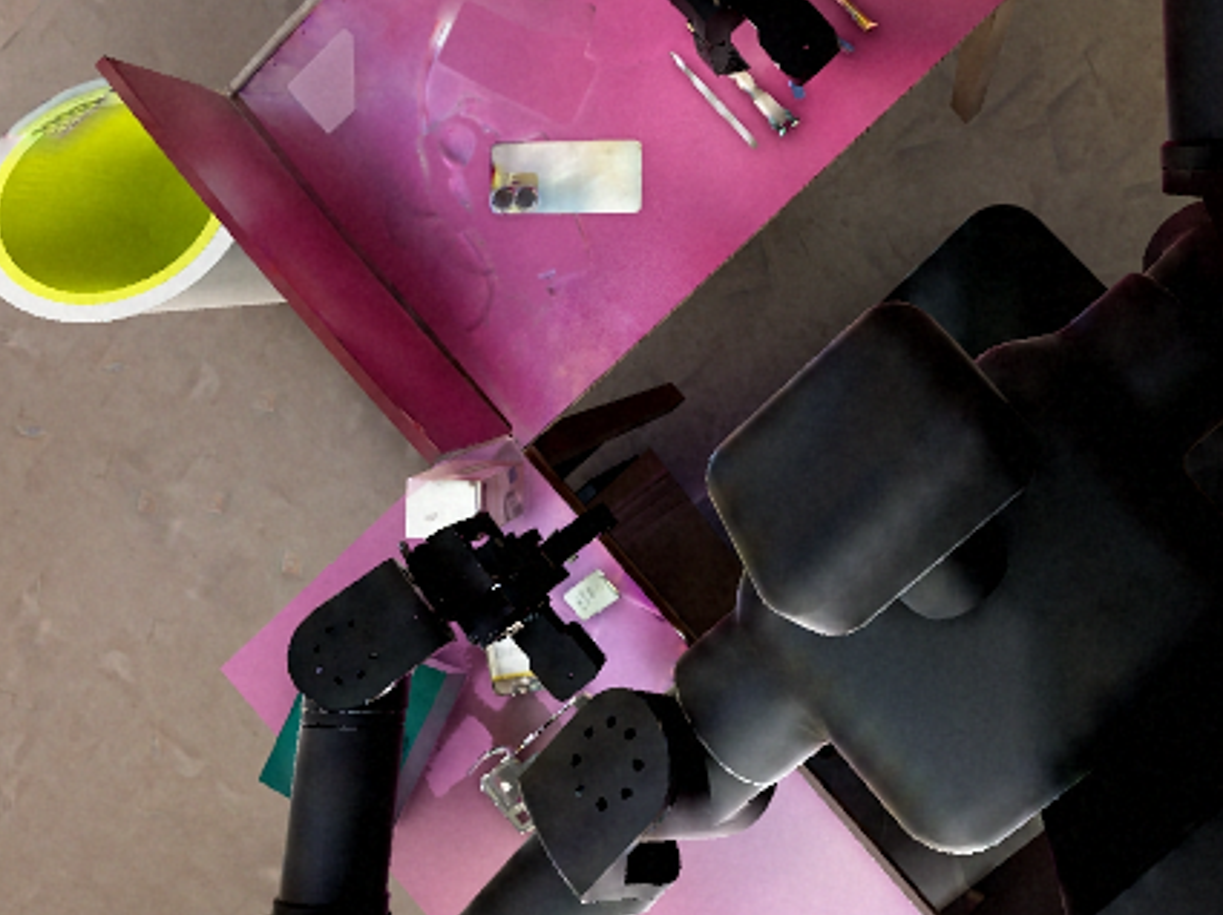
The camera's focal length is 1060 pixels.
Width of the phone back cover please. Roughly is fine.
about 7 cm
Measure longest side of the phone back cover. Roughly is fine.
about 17 cm
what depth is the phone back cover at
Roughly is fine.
about 112 cm
